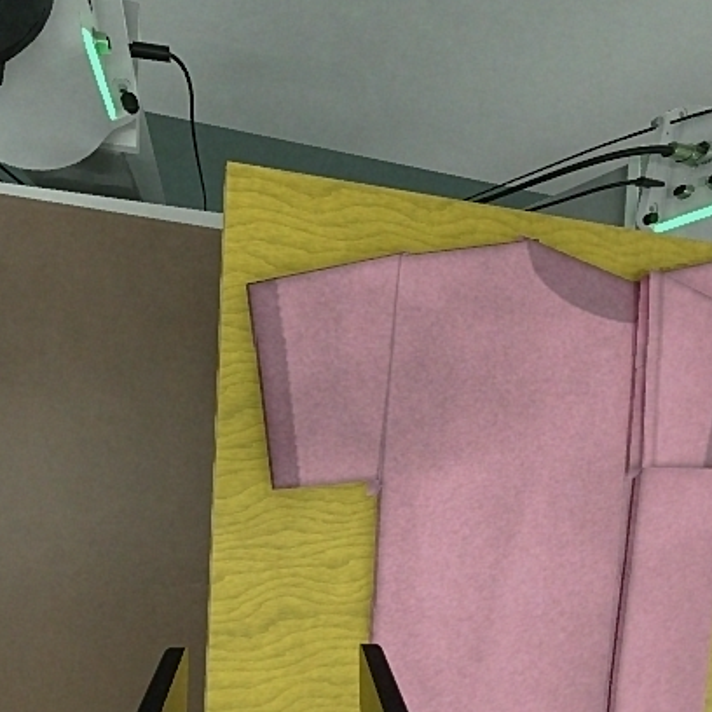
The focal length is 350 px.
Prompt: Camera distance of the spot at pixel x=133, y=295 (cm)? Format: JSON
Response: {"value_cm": 22.0}

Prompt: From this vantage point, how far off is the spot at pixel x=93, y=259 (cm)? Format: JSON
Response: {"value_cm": 20.8}

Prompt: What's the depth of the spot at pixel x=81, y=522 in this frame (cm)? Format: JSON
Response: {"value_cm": 20.3}

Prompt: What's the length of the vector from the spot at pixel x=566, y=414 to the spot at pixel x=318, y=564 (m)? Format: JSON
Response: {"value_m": 0.164}

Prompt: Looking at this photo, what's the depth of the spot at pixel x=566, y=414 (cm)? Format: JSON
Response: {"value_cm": 23.4}

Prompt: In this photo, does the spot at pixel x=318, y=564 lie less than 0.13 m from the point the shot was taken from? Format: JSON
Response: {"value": false}

